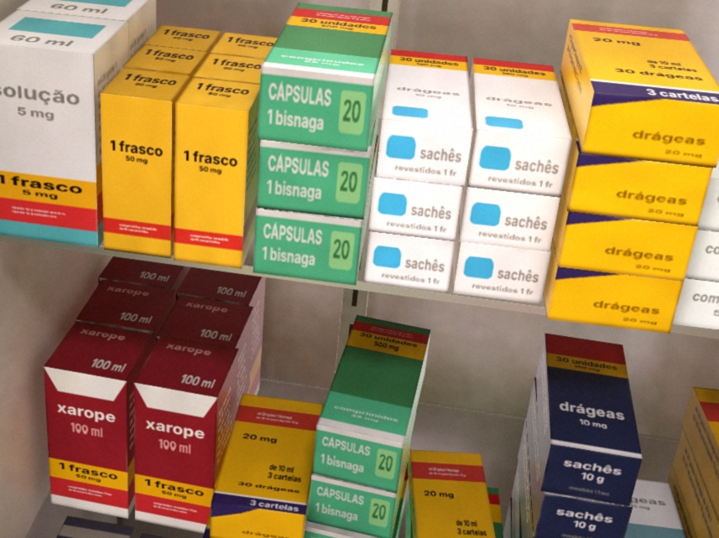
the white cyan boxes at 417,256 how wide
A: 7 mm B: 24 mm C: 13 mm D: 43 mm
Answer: D
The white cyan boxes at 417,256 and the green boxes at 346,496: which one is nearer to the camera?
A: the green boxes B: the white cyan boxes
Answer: B
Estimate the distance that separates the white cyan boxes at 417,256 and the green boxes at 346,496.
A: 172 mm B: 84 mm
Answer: A
